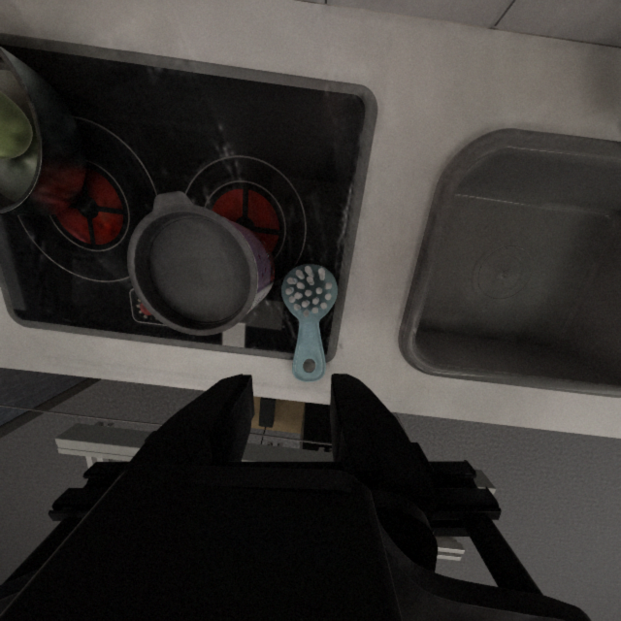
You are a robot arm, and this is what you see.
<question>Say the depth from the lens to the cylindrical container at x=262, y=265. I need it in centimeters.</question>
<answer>11.5cm</answer>
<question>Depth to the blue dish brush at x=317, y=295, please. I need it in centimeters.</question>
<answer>14.7cm</answer>
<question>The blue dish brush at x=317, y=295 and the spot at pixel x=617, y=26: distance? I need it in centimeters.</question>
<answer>22.3cm</answer>
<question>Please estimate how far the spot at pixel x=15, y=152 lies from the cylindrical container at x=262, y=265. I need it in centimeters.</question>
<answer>17.3cm</answer>
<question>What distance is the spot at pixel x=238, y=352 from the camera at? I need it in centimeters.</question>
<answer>17.4cm</answer>
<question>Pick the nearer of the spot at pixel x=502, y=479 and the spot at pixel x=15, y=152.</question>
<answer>the spot at pixel x=15, y=152</answer>
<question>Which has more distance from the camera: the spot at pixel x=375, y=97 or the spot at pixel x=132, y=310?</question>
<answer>the spot at pixel x=132, y=310</answer>
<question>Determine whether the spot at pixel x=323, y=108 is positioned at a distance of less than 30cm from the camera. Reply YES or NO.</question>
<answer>YES</answer>
